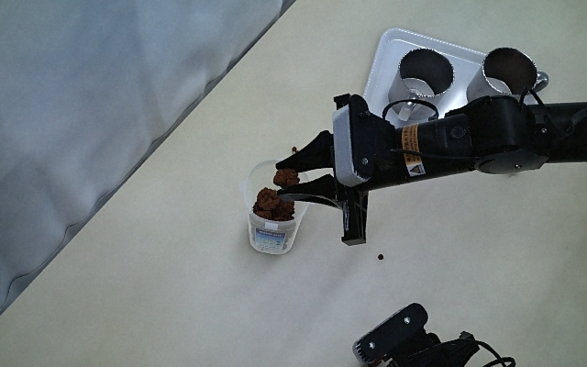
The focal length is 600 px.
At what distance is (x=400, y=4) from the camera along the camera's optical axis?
1.009m

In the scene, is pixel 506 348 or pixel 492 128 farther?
pixel 506 348

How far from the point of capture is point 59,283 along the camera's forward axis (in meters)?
0.799

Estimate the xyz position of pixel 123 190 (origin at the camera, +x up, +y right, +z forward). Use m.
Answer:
(-0.010, -0.243, 0.853)

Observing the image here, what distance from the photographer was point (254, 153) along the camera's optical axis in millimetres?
889

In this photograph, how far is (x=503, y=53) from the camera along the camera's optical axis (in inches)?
35.51

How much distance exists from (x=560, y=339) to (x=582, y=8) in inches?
22.68

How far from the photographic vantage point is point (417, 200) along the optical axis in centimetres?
88.0

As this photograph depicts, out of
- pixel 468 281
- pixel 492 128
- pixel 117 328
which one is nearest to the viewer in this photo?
pixel 492 128

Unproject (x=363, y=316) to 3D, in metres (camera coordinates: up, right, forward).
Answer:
(-0.180, 0.096, 0.812)

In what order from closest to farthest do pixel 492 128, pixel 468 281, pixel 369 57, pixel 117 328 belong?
pixel 492 128 < pixel 117 328 < pixel 468 281 < pixel 369 57

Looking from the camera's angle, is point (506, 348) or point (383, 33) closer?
point (506, 348)

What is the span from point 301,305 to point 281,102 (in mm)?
315

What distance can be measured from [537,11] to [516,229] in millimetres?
403

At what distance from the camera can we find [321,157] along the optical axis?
64.0cm

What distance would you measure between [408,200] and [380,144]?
1.105 ft

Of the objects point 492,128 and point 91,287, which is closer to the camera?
point 492,128

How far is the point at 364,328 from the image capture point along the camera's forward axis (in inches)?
31.74

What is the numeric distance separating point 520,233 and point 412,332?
0.354m

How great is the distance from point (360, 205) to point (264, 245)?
0.721 ft

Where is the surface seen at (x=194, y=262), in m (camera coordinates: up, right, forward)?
(-0.109, -0.136, 0.823)

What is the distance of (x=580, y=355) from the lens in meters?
0.814

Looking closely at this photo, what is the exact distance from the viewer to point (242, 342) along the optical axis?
78.8cm
